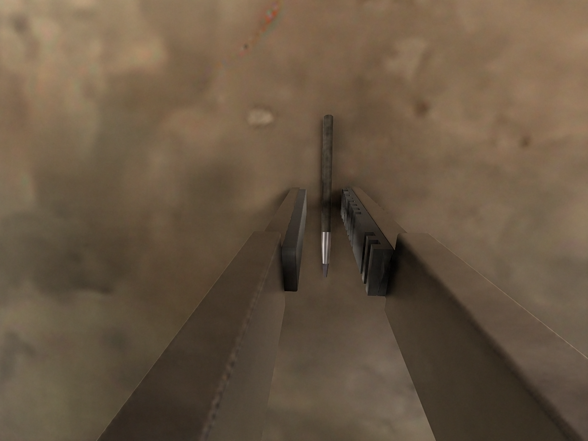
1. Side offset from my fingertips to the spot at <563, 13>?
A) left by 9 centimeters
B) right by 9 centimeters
B
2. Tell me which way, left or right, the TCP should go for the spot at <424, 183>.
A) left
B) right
B
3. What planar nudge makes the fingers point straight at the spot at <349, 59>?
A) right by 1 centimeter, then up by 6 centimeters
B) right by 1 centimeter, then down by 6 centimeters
A
